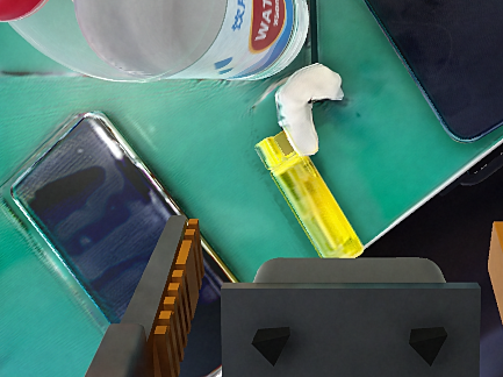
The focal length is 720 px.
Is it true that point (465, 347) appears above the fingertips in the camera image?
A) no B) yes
A
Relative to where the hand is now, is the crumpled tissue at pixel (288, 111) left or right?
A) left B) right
A
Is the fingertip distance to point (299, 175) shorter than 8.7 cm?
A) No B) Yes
A
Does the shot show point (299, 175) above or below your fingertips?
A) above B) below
A
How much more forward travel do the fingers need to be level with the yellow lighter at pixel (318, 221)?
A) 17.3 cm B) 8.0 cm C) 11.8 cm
A
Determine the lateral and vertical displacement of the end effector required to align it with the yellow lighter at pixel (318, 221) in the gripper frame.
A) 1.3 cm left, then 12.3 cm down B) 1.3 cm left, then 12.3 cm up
A
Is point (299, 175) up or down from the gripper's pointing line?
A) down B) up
A
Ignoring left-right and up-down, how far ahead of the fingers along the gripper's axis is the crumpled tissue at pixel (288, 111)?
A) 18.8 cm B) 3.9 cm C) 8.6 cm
A
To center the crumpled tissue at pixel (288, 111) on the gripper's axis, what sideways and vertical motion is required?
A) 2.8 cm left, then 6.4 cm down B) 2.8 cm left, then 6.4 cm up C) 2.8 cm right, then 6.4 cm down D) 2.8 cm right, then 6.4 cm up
A
